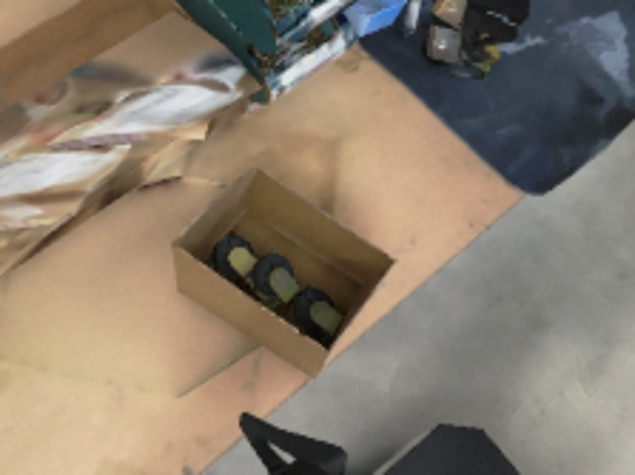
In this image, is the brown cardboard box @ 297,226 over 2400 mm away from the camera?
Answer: No
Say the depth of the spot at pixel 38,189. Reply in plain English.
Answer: The camera's distance to the spot at pixel 38,189 comes out to 915 mm.
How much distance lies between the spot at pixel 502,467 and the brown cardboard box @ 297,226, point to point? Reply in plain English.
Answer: Taking depth into account, the spot at pixel 502,467 and the brown cardboard box @ 297,226 are 974 mm apart.
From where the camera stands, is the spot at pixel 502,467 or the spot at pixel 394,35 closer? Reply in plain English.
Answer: Of the spot at pixel 502,467 and the spot at pixel 394,35, nearest the camera position is the spot at pixel 394,35.
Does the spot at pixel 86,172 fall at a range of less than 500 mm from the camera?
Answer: No
